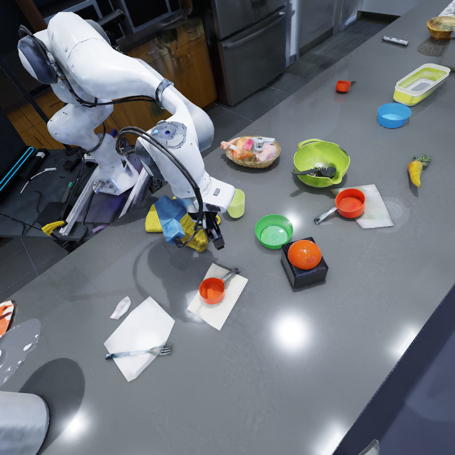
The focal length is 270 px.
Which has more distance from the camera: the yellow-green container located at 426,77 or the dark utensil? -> The yellow-green container.
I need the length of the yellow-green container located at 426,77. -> Approx. 0.252 metres.
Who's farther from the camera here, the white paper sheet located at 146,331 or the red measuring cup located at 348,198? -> The red measuring cup.
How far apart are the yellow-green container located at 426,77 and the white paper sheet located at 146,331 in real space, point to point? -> Approx. 1.571 metres.
